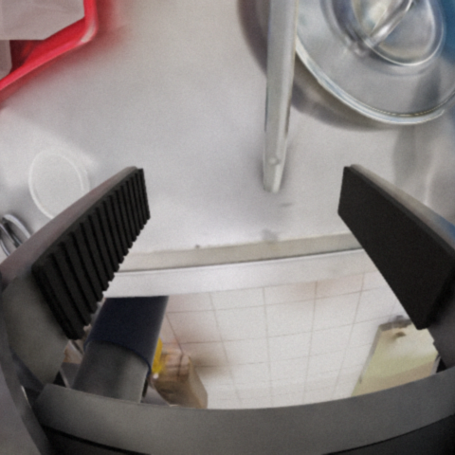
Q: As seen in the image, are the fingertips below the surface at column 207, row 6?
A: Yes.
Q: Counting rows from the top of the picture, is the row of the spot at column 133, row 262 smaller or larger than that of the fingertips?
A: Larger.
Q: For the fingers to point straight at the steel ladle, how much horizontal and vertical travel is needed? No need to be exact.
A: Right by 2 cm; up by 5 cm.
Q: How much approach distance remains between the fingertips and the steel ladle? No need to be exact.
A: 7 cm.
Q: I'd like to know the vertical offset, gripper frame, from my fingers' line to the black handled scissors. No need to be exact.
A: Down by 8 cm.
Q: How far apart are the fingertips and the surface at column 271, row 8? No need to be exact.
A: 10 cm.
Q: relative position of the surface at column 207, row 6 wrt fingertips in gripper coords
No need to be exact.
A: Left by 3 cm; up by 13 cm; forward by 15 cm.
